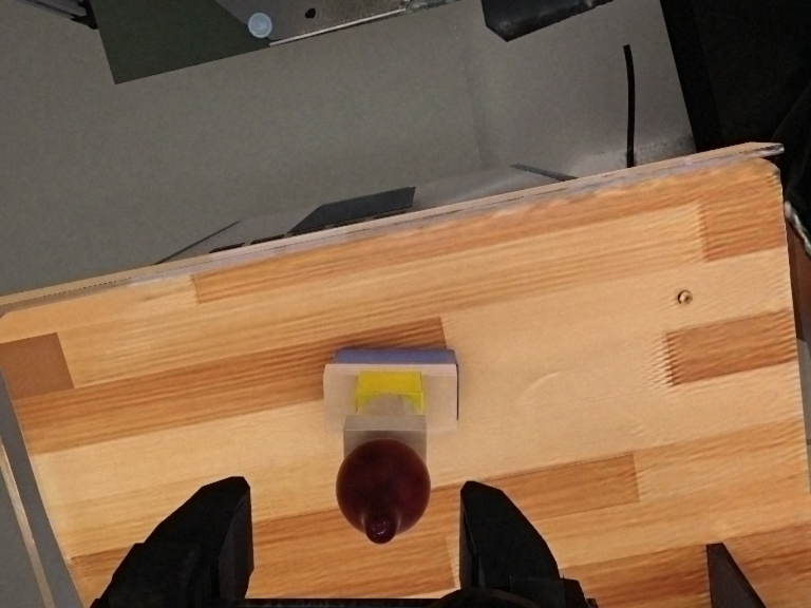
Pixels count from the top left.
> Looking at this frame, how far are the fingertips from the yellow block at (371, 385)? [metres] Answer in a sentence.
The gap from the gripper tips to the yellow block at (371, 385) is around 0.129 metres.
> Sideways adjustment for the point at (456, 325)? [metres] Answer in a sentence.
Measured sideways from the fingers, the position of the point at (456, 325) is 0.038 metres right.
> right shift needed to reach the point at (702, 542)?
Yes.
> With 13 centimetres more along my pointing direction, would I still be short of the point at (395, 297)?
Yes.
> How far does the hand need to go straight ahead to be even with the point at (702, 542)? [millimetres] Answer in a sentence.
Depth-wise, along the approach, the point at (702, 542) lies in front of the fingers by 195 millimetres.
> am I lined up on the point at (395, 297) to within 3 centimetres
Yes.
